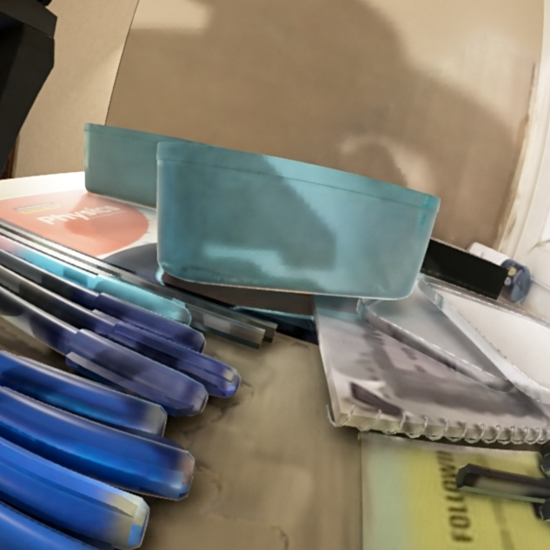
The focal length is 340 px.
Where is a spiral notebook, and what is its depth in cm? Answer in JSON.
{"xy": [424, 399], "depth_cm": 9.9}
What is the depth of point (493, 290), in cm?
27.3
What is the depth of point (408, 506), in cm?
6.4
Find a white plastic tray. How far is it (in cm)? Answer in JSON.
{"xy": [533, 344], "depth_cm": 16.3}
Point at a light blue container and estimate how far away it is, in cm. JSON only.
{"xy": [310, 207], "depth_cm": 13.7}
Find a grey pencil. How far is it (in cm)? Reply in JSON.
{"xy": [221, 325], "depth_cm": 12.9}
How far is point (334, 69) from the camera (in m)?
0.40
